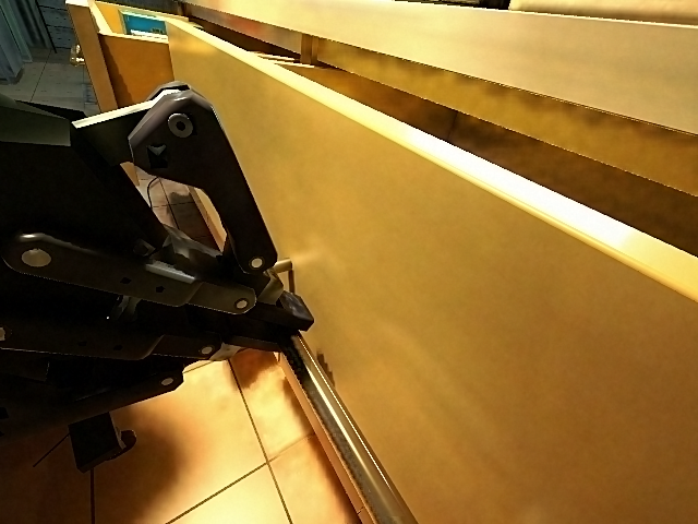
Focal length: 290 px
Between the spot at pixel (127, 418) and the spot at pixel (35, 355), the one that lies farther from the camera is the spot at pixel (127, 418).
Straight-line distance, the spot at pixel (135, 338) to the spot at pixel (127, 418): 95 centimeters.
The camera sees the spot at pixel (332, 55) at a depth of 40 centimeters.
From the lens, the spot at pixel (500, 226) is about 7 centimeters away.
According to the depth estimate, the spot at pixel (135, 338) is 9 centimeters from the camera.
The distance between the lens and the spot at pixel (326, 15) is 34 centimeters.
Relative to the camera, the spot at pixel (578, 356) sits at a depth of 6 centimeters.
